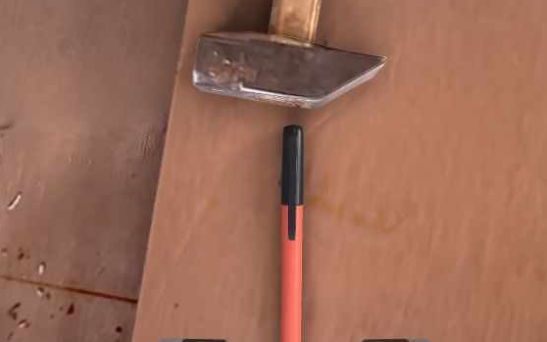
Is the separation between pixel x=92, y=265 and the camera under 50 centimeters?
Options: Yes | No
Yes
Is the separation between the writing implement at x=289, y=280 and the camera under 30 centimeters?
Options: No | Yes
Yes
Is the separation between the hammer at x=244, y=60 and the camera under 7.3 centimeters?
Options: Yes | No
No
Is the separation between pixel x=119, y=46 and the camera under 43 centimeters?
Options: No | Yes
Yes
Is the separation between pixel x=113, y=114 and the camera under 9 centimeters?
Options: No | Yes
No
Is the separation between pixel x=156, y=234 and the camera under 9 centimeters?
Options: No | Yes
No
